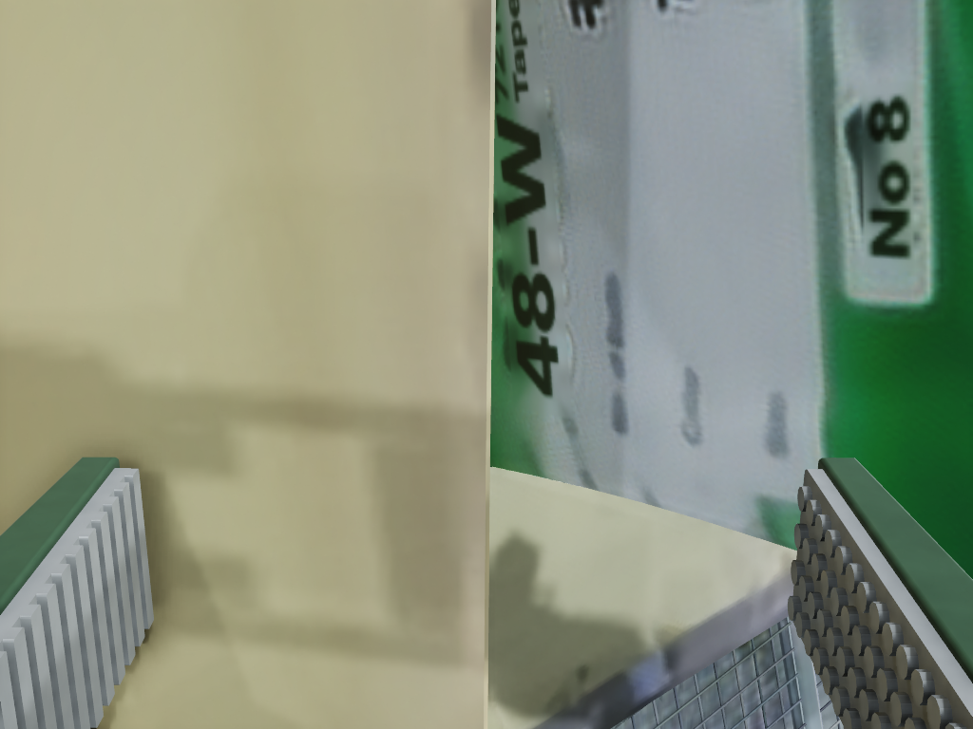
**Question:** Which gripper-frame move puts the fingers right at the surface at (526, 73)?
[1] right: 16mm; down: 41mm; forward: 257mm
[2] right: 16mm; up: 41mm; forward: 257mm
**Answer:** 2

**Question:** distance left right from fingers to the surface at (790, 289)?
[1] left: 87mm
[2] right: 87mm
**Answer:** 2

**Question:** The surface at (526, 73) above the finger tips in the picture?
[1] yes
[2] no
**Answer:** 1

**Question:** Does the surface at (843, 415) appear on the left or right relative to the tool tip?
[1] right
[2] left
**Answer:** 1

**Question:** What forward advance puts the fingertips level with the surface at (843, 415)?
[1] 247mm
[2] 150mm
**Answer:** 2

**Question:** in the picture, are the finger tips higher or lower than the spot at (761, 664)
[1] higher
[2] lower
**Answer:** 1

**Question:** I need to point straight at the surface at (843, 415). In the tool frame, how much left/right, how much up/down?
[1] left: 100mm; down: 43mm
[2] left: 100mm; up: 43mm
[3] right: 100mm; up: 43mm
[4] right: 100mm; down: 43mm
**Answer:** 4

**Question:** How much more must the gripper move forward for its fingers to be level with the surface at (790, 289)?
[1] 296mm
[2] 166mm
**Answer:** 2

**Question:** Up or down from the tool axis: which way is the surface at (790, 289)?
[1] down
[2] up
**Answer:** 1

